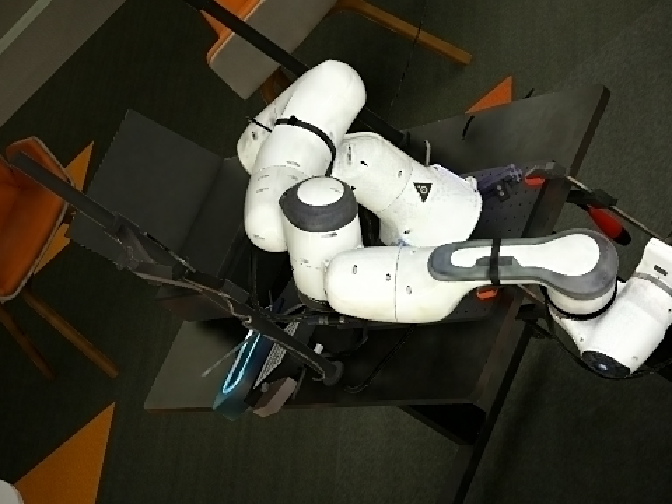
### Is point (538, 363) nearer to the point the photo was taken from than point (597, 333)? Answer yes or no.
No

### From where this photo was taken, how far away is point (279, 359)?
11.9 feet

### Depth comparison between point (528, 102) and point (671, 210): which is farther?
Point (671, 210)

### How far is point (206, 378) to point (279, 359)?
1.1 feet

### How far apart are point (287, 307) and point (671, 210) in real space, point to point?
3.6 feet

### What's the distance to point (206, 378) from the camera position?
12.9 feet

